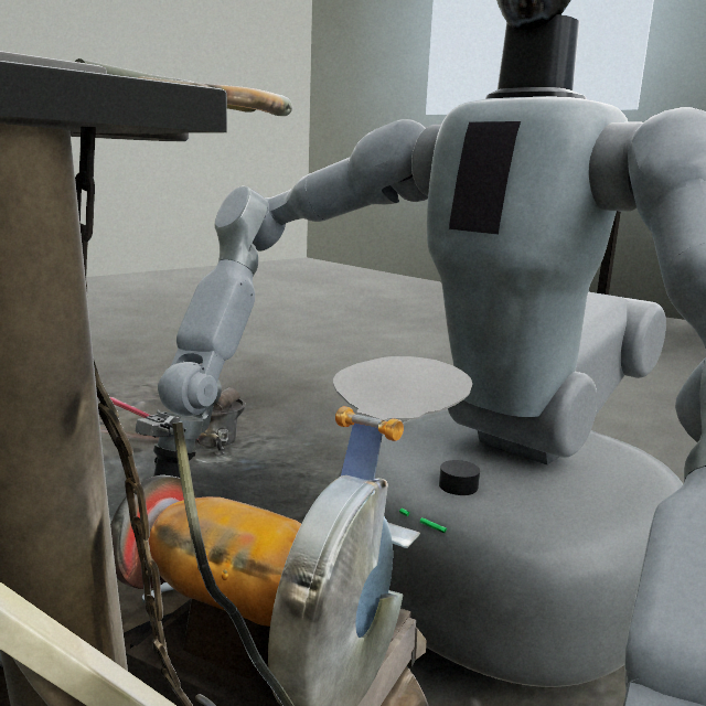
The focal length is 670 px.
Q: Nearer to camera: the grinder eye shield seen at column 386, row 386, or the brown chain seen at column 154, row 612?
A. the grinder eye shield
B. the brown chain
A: B
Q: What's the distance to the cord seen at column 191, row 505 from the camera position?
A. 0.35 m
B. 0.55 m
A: A
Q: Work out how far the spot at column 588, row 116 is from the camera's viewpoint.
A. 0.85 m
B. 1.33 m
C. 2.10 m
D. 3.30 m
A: A
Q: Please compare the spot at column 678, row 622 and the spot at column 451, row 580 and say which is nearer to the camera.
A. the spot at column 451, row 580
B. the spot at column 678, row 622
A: B
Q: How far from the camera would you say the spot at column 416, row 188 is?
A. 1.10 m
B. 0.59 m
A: A
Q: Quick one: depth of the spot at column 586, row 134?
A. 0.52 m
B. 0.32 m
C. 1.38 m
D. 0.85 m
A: D
